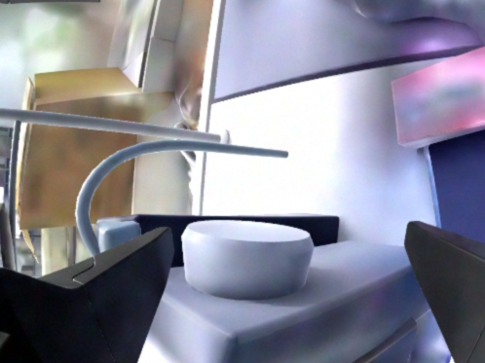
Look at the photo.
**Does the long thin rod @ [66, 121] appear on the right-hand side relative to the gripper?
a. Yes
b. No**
b

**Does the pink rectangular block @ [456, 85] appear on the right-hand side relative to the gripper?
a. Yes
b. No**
a

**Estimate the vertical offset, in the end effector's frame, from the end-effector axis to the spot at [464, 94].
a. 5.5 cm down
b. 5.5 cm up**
b

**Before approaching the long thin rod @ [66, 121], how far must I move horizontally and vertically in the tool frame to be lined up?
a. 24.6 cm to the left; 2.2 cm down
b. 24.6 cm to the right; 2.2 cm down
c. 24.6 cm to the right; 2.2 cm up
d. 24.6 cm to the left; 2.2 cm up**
d

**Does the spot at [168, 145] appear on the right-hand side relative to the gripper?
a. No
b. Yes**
a

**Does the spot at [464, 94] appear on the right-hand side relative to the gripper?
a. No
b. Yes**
b

